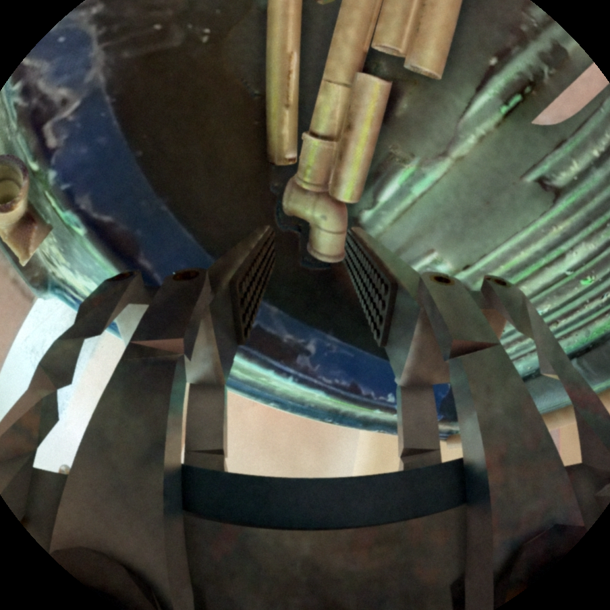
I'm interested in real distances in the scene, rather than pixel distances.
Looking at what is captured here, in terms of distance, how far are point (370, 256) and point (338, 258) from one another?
8.8 cm

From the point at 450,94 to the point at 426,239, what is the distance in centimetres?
9.4

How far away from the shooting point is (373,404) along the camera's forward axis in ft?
0.624

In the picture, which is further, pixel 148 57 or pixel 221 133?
pixel 221 133

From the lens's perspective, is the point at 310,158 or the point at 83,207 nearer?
the point at 83,207

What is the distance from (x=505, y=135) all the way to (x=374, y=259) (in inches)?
4.37

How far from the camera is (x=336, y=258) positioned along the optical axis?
0.551 feet

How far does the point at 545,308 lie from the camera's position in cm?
12.9

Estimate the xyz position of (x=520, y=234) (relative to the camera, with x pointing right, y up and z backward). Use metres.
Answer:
(0.134, 0.042, -0.113)

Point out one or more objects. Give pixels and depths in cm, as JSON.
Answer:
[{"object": "brown elbow fitting", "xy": [32, 236], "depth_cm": 6.4}, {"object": "short brown pipe", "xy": [359, 119], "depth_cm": 10.2}]

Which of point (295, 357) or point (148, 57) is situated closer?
point (148, 57)

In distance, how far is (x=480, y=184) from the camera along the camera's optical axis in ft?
0.358

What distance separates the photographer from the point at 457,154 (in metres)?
0.104

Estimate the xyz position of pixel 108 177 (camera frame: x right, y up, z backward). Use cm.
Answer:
(-8.8, 5.5, -7.9)

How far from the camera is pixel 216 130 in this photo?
0.119 m

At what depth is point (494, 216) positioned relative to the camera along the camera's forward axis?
0.116 m

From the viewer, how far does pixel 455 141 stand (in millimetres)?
100

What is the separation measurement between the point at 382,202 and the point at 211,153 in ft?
0.364
